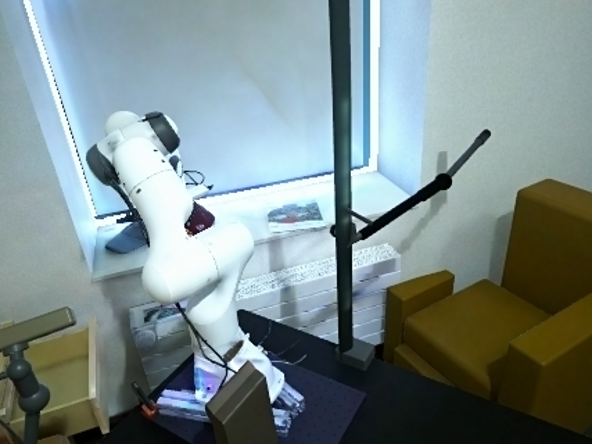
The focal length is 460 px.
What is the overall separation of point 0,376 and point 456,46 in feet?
5.497

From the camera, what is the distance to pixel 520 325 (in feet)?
5.767

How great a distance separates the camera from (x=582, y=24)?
1.820 meters

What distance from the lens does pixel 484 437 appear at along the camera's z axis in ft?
3.359

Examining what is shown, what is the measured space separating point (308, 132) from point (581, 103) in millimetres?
1177

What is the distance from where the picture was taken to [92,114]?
1773 mm

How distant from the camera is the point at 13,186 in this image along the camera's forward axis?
4.672ft

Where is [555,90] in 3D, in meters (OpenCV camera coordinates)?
(1.071, -0.541, 1.920)

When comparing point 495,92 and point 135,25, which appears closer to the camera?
point 135,25

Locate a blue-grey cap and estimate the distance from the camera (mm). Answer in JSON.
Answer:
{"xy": [133, 237], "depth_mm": 1786}

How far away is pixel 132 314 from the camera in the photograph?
1.698m

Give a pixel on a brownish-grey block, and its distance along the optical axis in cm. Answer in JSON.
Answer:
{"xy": [239, 401], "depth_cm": 83.4}

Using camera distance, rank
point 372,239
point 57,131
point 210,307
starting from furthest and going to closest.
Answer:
point 372,239, point 57,131, point 210,307

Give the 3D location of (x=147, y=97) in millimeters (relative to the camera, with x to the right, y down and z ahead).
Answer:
(-576, -482, 1804)

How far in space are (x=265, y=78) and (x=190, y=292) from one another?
123.3cm

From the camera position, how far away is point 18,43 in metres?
1.336

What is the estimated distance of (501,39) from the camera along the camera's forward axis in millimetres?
1735

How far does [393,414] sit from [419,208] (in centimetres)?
105.2

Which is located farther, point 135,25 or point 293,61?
point 293,61

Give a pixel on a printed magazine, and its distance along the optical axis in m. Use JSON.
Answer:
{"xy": [305, 211], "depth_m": 1.938}
